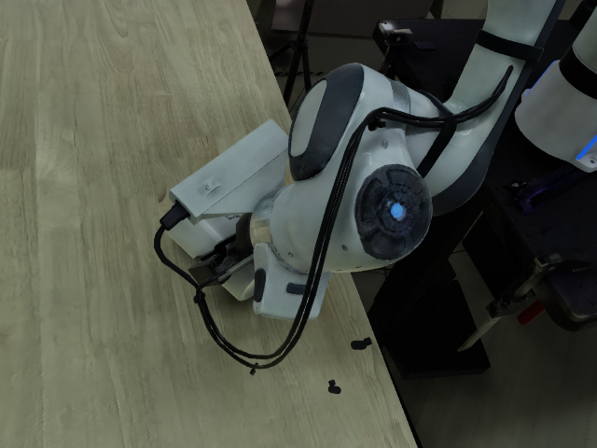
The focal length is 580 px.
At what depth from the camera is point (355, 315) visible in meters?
0.754

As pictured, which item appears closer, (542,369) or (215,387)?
(215,387)

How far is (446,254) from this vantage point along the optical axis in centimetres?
112.4

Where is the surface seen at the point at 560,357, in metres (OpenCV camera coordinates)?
(0.756, 0.386, 1.657)

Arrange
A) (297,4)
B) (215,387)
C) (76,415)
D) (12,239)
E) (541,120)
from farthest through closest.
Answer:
(297,4) → (541,120) → (12,239) → (215,387) → (76,415)

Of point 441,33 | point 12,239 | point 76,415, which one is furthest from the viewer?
point 441,33

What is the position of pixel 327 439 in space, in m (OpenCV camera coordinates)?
(0.033, 0.240, 0.644)

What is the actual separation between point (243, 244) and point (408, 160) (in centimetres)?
21.7

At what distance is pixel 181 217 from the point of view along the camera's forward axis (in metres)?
0.534

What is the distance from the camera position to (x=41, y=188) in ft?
2.510

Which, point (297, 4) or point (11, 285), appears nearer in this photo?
point (11, 285)

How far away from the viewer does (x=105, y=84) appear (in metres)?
0.915

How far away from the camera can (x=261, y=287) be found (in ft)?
1.759

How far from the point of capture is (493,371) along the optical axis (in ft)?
5.177

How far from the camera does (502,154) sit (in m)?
0.917

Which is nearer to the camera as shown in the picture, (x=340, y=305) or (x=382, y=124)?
(x=382, y=124)

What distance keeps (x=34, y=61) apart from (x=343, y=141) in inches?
26.37

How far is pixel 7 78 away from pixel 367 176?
0.694 metres

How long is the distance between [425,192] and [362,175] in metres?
0.055

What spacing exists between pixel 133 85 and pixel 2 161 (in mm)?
244

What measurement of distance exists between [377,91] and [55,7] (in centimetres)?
77.4

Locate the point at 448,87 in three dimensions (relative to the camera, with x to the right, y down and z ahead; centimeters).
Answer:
(25.2, -23.0, 96.7)

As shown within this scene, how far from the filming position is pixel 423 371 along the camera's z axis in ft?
4.839
